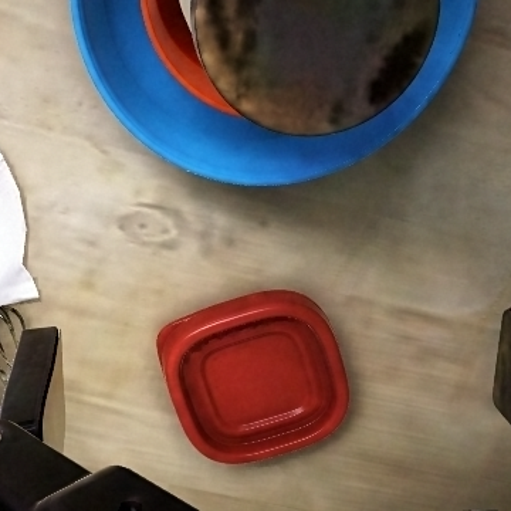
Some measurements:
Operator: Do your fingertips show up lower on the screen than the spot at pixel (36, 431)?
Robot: no
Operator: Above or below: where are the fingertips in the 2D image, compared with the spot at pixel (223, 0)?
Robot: below
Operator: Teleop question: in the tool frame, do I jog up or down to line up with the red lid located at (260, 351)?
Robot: down
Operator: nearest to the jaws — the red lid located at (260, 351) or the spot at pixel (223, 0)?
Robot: spot at pixel (223, 0)
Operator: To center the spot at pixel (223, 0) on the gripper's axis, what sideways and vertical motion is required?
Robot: left by 0.010 m and up by 0.067 m
